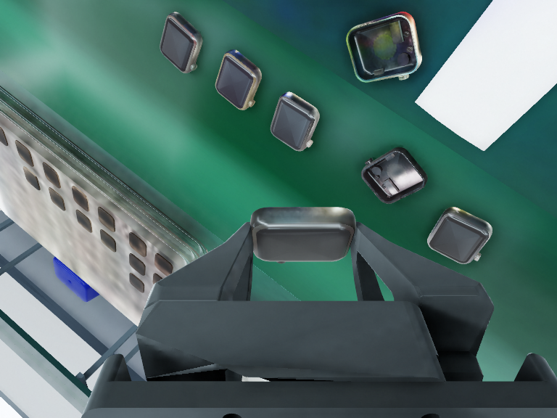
depth to the case at <179, 35>: 0.351m
depth of the surface at <372, 64>: 0.281m
the surface at <125, 269> distance from viewpoint: 0.656m
the surface at <171, 371> distance from lens: 0.100m
sensor-to-surface at <310, 334> distance: 0.097m
the surface at <42, 197> z distance from camera: 0.677m
the surface at <94, 210> range from camera: 0.587m
the surface at <30, 131> camera depth: 0.596m
